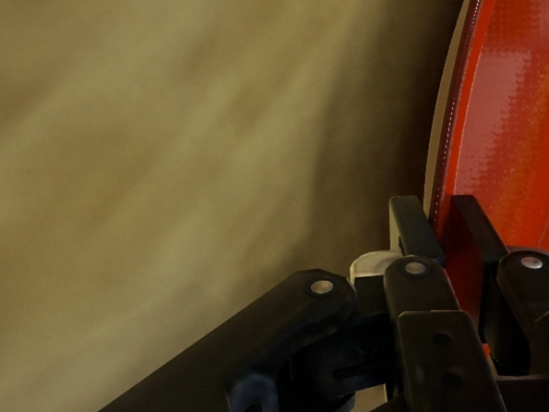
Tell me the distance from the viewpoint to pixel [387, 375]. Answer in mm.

125 mm

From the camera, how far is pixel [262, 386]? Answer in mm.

104 mm

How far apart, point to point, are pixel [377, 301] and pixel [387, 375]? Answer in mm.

15 mm

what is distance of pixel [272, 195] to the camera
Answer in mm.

159 mm

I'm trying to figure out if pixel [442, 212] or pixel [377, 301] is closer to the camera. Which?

Pixel [377, 301]

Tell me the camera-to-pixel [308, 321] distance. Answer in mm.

112 mm

